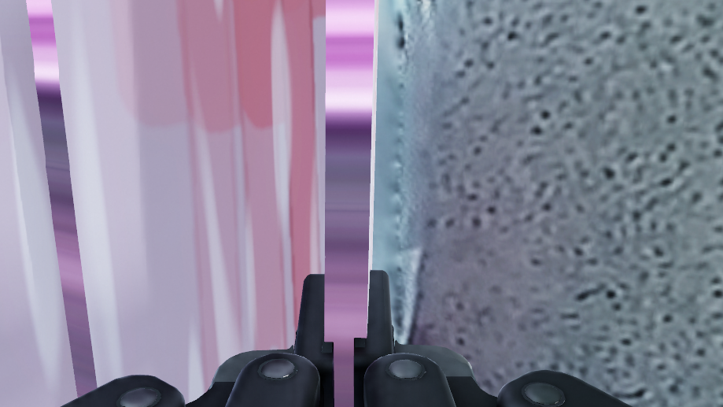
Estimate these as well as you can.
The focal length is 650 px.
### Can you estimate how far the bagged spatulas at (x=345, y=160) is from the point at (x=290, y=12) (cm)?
Roughly 8.5 cm

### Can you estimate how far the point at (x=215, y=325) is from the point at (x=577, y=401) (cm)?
Roughly 9.9 cm

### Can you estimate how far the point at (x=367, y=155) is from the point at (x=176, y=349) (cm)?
Roughly 7.8 cm

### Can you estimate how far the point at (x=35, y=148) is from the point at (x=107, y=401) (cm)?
Roughly 6.4 cm

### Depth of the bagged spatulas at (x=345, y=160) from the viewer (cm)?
Roughly 9.9 cm

